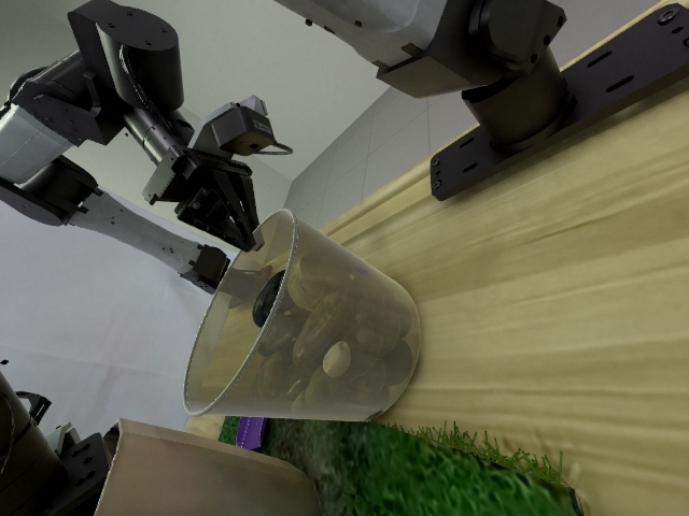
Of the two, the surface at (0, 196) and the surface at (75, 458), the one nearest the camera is the surface at (75, 458).
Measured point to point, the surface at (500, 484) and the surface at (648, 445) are 77 mm apart.
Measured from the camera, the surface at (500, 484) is 162 mm away.
